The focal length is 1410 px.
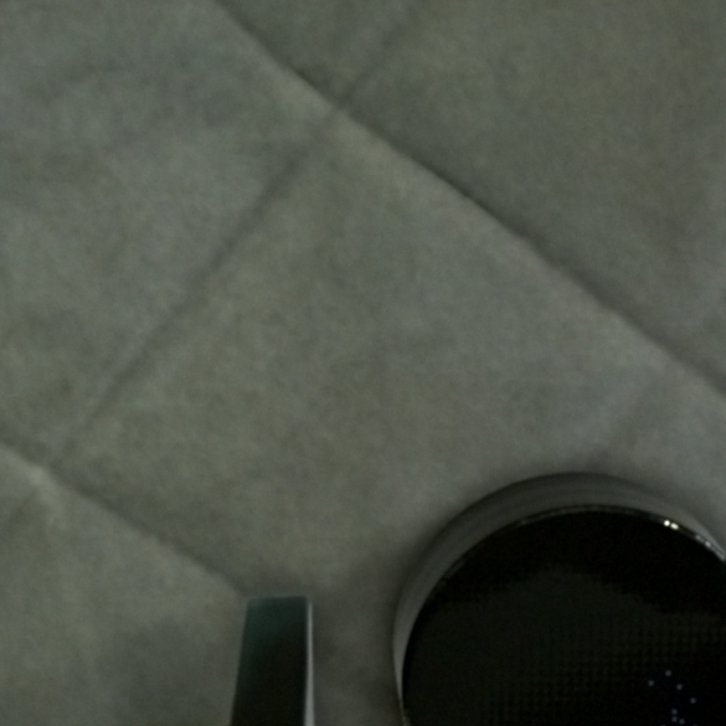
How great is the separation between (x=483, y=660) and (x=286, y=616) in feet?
0.081

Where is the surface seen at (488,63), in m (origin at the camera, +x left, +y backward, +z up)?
(-0.014, -0.161, 0.034)

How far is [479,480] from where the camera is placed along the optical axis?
0.172 metres

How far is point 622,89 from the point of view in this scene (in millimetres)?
162

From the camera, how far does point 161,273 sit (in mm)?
165

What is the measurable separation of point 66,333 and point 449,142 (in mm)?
50

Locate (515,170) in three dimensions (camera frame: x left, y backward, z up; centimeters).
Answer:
(-1.8, -16.4, 2.3)

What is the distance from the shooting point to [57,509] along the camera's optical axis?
0.562ft

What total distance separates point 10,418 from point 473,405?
5.5cm

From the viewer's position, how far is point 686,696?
165mm

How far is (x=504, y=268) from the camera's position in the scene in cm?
16.7

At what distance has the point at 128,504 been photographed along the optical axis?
0.564ft

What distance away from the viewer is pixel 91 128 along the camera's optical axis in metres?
0.161

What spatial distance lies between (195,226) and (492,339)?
37 mm

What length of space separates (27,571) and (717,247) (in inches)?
3.62

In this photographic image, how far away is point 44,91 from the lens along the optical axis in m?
0.161

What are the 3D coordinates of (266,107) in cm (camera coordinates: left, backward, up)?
(1.1, -16.2, 2.9)
